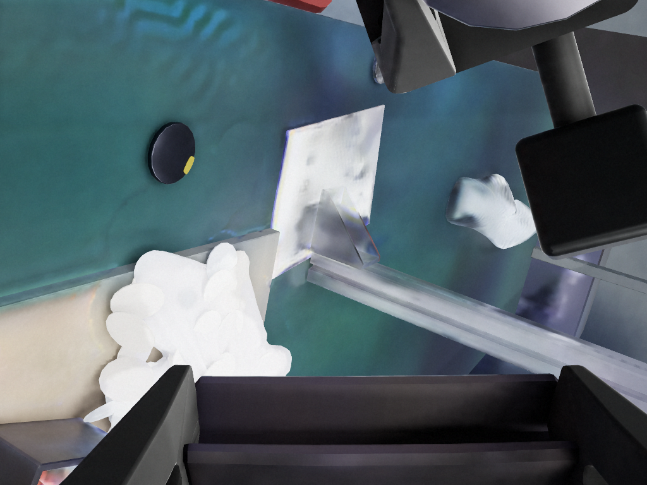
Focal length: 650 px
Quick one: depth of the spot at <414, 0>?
approx. 13.1 cm
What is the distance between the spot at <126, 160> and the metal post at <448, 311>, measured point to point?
approx. 40.5 cm
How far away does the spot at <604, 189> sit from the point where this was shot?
approx. 20.6 cm
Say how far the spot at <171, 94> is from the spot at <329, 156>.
approx. 28.9 cm
